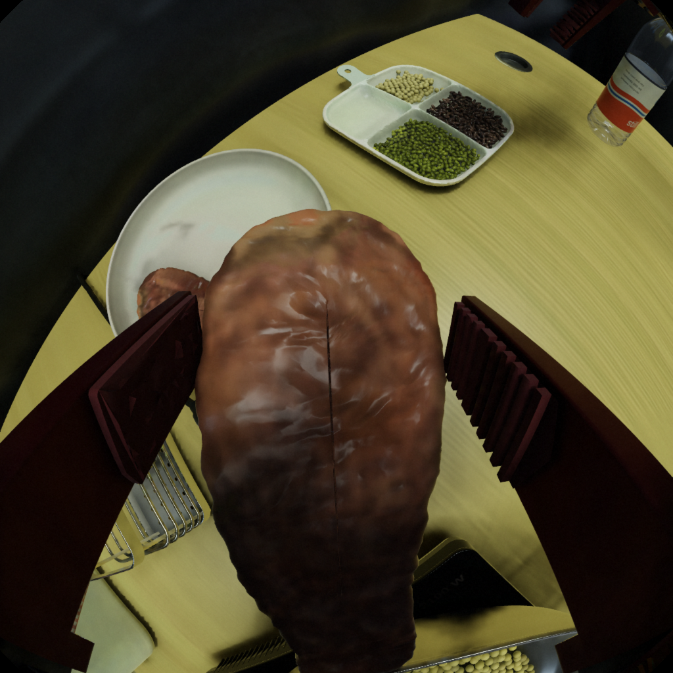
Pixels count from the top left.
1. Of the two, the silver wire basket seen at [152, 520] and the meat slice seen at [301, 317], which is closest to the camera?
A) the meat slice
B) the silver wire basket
A)
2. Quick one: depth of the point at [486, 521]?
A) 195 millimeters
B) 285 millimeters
A)
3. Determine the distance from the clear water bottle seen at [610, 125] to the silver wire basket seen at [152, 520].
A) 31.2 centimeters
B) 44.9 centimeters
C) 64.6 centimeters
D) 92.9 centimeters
C)
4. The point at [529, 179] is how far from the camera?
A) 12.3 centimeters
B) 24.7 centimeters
B)
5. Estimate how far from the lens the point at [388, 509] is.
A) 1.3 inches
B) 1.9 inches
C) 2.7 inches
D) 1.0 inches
C)
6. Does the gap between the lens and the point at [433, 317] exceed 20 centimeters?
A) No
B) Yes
A)
